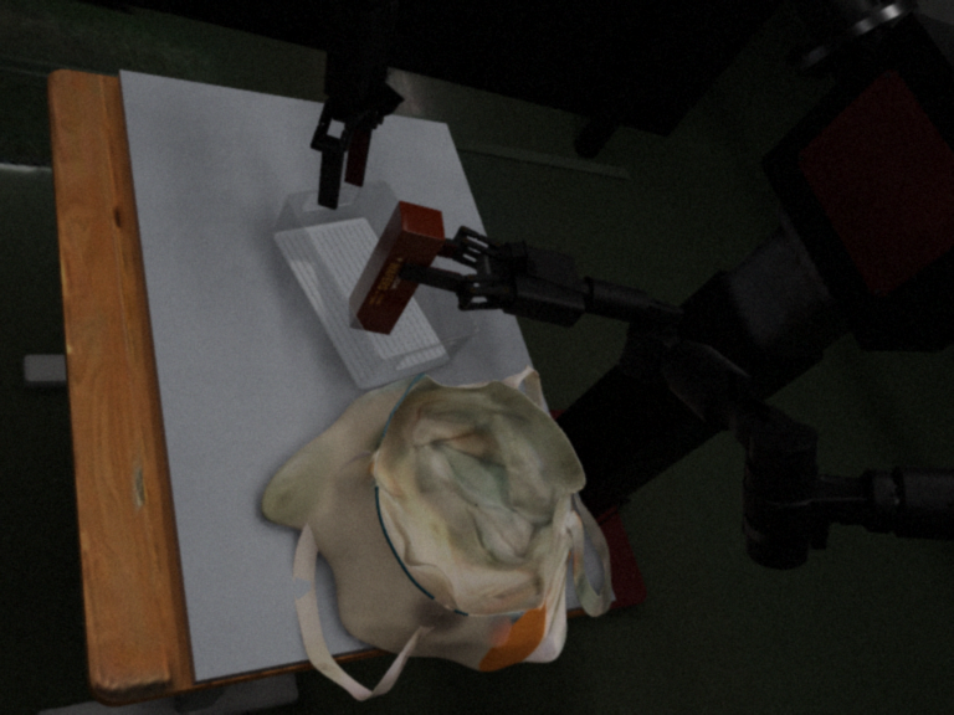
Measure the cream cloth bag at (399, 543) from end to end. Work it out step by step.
True size ~ 34.9 cm
Endpoints: (293, 578), (584, 485)
Size in pixels = sqrt((584 - 293)**2 + (578 - 485)**2) = 305 px
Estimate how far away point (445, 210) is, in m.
1.289
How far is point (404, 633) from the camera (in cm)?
85.9
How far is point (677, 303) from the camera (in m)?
2.529
